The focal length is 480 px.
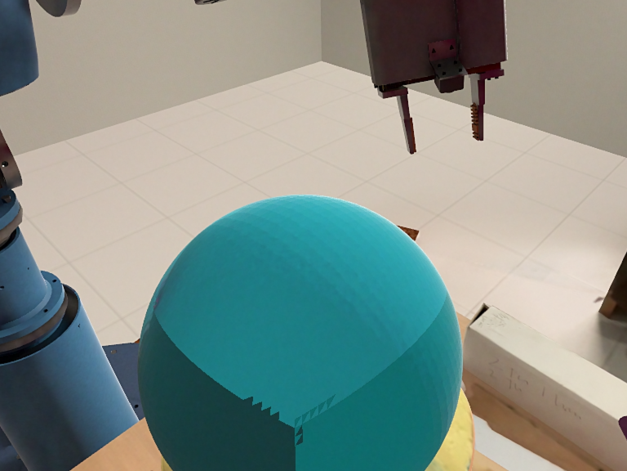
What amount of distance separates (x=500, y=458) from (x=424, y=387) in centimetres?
48.5

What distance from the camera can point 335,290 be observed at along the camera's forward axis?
0.094m

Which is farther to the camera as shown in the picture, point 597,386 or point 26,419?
point 26,419

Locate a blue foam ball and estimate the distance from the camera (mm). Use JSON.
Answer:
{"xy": [372, 342], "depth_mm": 93}

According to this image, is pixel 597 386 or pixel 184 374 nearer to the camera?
pixel 184 374

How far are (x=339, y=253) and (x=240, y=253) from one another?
2.1 cm

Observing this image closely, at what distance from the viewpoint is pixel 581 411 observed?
1.624 ft

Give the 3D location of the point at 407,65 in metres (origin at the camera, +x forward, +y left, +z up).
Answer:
(0.474, -0.094, 0.169)

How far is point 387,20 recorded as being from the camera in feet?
1.504

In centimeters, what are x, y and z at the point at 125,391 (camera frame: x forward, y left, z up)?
(104.2, 39.5, -32.8)

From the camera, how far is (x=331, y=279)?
0.096 meters

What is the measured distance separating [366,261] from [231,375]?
0.035 meters

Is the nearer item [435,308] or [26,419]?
[435,308]

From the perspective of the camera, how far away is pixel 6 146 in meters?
0.556

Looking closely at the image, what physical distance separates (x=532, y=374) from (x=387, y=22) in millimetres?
407

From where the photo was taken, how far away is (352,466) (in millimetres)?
93

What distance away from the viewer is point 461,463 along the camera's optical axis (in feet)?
0.477

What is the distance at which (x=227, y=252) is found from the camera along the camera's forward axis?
4.06 inches
